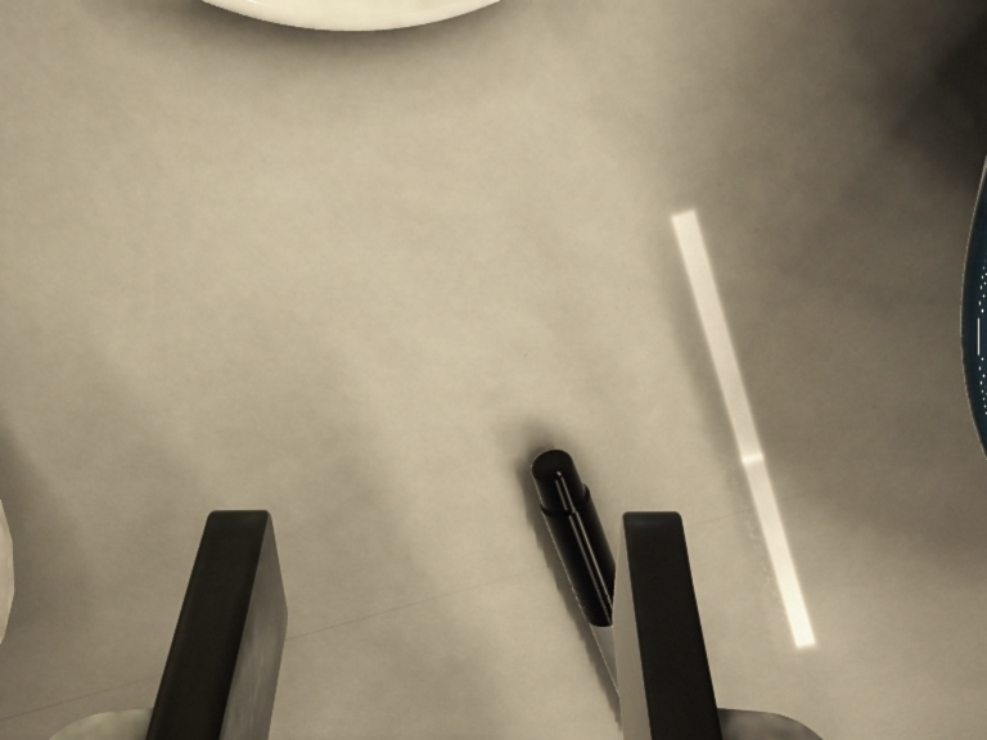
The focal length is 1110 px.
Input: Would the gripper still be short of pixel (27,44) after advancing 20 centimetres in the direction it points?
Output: No.
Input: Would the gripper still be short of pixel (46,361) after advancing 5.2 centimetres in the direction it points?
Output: Yes.
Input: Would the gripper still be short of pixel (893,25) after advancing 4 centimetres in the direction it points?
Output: Yes.
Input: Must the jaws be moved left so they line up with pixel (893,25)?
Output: No.
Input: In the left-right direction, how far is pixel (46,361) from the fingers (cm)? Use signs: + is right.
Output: -9.1
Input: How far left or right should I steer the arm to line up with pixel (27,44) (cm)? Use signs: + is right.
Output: -7.9
